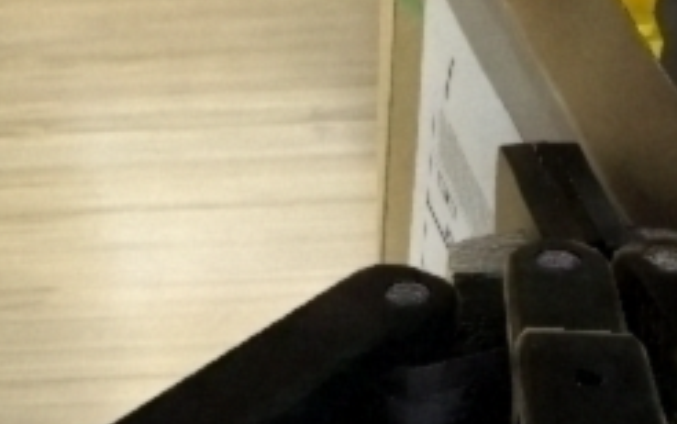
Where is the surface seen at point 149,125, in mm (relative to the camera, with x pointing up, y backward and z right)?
(38, -468, -82)

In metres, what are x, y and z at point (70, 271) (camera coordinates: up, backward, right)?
(-0.029, -0.540, -0.133)

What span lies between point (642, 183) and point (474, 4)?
7.5cm

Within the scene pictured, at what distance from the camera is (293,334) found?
114mm

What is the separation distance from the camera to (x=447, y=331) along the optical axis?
118mm

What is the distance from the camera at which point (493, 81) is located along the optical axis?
0.221 m

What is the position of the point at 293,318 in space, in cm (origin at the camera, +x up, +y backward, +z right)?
(-1.1, -11.7, -0.5)

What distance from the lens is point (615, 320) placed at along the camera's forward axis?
0.114 meters

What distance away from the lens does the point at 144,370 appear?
0.603 metres

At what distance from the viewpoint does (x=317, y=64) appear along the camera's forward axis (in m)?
0.444

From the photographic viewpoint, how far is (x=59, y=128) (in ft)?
1.537

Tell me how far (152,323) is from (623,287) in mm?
468

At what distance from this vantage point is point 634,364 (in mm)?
100

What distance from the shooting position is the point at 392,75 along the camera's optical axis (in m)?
0.311
